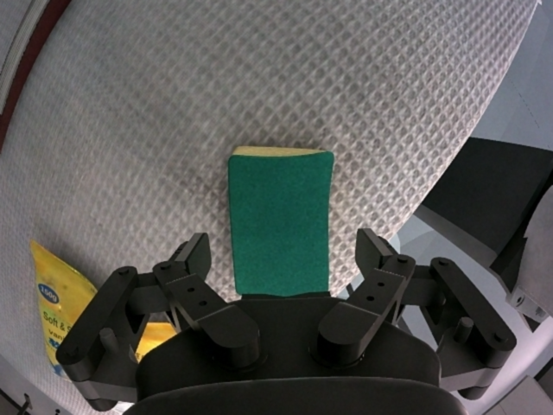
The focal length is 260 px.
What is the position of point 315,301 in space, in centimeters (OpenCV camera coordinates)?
(1.3, 3.1, 8.3)

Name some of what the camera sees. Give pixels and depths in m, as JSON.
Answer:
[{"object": "green sponge", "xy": [278, 241], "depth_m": 0.162}]

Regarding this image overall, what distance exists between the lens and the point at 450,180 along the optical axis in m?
0.33

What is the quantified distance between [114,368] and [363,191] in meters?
0.17

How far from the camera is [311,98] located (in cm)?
16.3

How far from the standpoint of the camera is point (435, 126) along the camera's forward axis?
0.17 metres

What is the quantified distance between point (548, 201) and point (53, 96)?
46.7cm

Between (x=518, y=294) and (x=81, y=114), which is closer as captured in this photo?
(x=81, y=114)

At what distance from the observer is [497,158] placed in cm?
25.7

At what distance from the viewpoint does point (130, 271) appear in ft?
0.33

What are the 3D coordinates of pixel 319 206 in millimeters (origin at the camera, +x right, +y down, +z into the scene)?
(26, -1, 157)

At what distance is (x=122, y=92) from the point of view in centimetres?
15.8

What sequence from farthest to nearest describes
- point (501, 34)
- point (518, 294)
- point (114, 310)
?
1. point (518, 294)
2. point (501, 34)
3. point (114, 310)

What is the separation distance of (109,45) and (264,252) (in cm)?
19.3

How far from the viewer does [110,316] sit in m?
0.07

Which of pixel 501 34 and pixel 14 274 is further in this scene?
pixel 14 274

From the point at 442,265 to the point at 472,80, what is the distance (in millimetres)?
163

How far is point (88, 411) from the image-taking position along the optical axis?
11.86 inches
